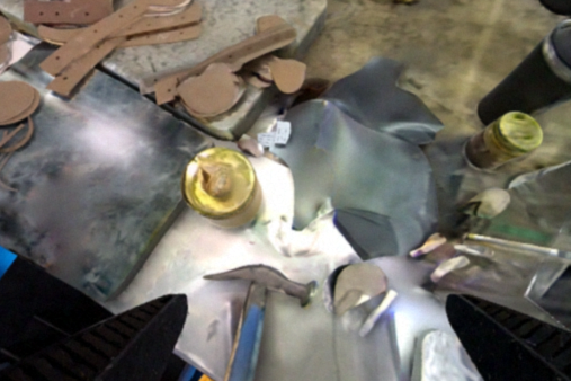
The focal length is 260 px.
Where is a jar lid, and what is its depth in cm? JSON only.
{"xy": [213, 174], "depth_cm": 28.8}
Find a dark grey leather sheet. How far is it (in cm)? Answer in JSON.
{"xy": [375, 124], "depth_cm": 39.2}
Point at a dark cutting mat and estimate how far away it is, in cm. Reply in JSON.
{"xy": [105, 185], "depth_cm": 34.3}
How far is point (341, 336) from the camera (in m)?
0.324
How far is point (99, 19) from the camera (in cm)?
41.0
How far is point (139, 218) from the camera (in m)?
0.334
